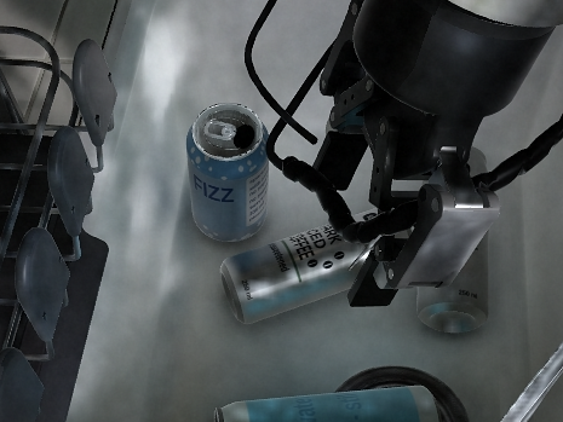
Say how far the surface at x=540, y=86 is from the dish rack located at x=42, y=271. Give it in cm.
48.3
Report the depth value at the surface at x=27, y=204. Give it in cm.
57.7
i need the depth for the drink container located at x=241, y=178
Give it in cm.
71.8
